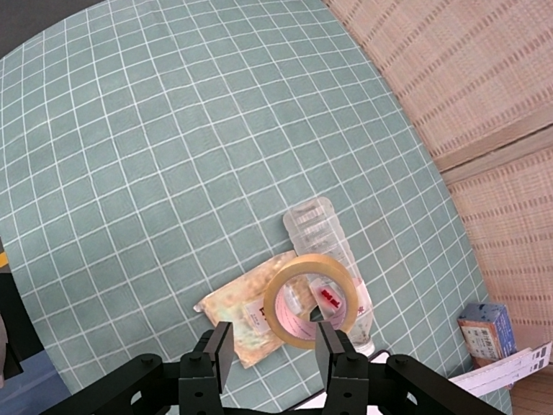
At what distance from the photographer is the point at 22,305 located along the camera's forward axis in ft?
1.03

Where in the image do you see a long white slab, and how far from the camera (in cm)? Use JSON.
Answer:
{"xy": [525, 359], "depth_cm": 31.5}

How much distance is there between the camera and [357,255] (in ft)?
1.31

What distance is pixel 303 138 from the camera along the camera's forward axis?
415mm

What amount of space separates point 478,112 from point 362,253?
0.993 feet

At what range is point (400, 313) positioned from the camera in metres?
0.40

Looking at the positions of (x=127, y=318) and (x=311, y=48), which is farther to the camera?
(x=311, y=48)

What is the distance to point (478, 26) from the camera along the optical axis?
28.0cm

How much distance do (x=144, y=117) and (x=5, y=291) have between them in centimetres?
35.7

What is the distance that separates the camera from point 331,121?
0.43 m

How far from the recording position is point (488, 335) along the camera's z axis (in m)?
0.36

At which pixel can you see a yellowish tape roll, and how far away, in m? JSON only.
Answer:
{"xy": [306, 330], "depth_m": 0.295}

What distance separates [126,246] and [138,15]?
0.41 metres

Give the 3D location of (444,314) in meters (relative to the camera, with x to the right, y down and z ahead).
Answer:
(0.302, 0.192, 0.422)

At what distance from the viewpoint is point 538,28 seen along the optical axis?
200mm

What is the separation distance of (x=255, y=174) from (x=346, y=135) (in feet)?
0.55

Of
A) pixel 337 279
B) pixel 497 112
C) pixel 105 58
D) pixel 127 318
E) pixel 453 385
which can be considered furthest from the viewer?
pixel 105 58

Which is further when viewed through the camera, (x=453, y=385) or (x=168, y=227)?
(x=168, y=227)

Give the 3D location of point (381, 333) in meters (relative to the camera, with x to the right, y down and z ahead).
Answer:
(0.162, 0.193, 0.386)
